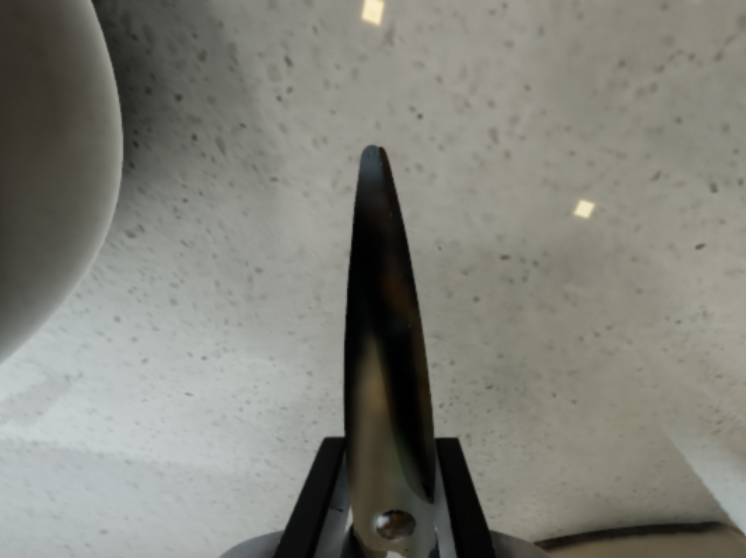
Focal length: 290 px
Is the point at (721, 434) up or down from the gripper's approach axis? down
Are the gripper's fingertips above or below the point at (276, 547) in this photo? above
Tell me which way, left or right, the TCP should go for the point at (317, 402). left
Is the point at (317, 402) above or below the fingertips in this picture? above
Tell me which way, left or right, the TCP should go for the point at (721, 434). right
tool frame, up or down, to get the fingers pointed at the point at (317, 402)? down
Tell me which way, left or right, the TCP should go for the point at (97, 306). left
